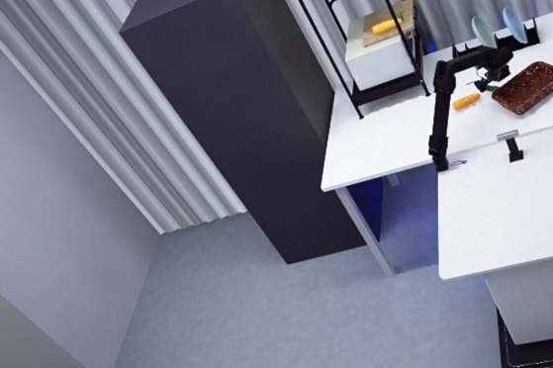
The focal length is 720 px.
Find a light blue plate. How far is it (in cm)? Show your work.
Location: (518, 32)
Opposite edges: (503, 8), (526, 42)
Span in the image = sqrt((526 - 503)**2 + (42 - 8)**2) = 41 px
Real span ~ 20.4 cm
Depth = focal length * real span / span in the image = 720 * 20.4 / 41 = 358.2 cm
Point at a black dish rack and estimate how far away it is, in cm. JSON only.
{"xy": [516, 46], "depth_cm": 345.8}
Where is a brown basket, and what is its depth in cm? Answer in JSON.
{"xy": [540, 76], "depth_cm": 323.8}
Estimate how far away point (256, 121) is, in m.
3.60
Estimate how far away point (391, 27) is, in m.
3.40
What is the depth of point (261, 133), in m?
3.65
